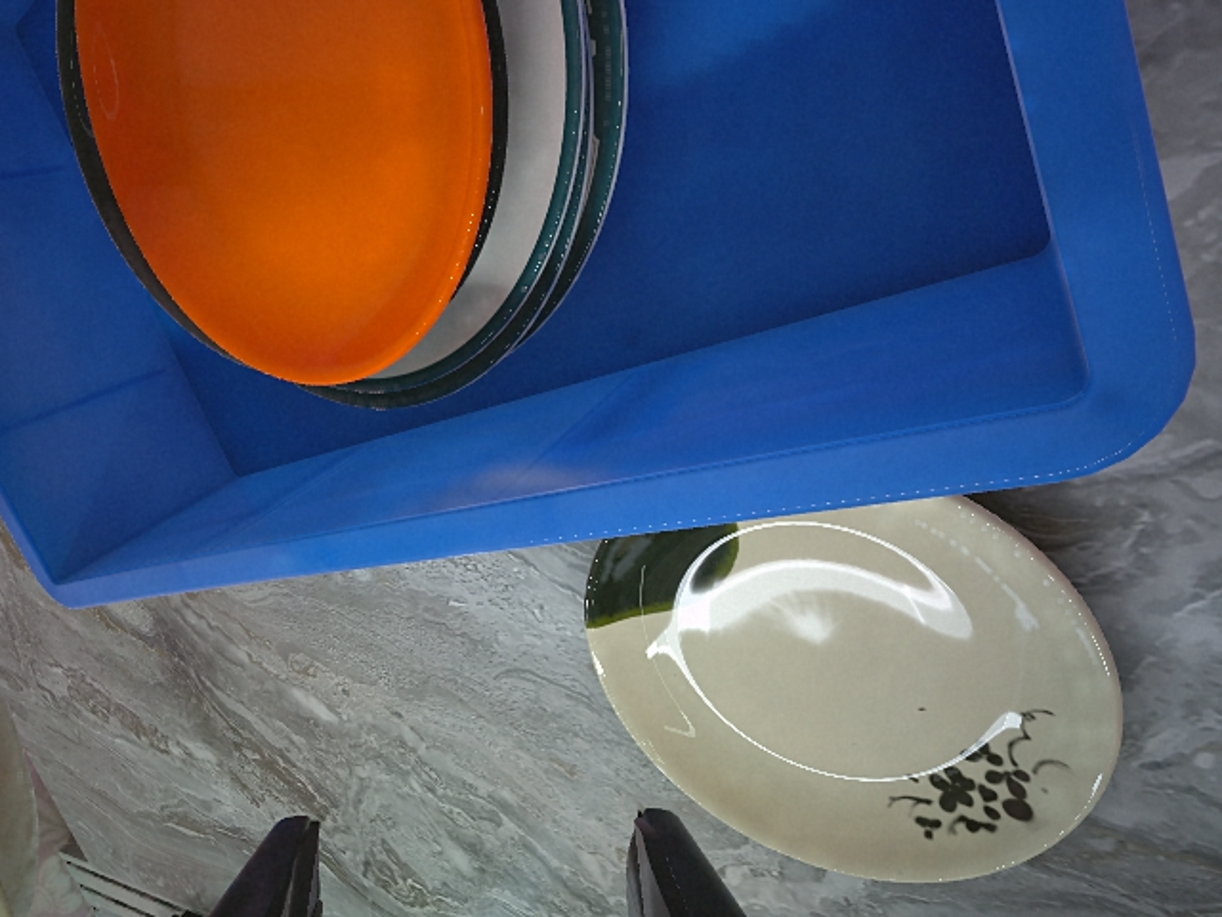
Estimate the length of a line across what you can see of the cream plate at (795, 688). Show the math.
Physical size ≈ 14.9 cm
Edges: (626, 728), (1114, 668)
Apparent size = √((1114 - 626)² + (728 - 668)²) = 492 px
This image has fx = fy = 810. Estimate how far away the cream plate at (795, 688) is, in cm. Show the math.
Depth = focal length · physical size / apparent size = 810 · 14.9 / 492 = 24.5 cm
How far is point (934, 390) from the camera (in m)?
0.138
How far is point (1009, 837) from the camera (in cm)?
23.4
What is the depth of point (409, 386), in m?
0.246
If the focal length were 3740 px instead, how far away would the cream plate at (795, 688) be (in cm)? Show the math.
Depth = focal length · physical size / apparent size = 3740 · 14.9 / 492 = 113.3 cm
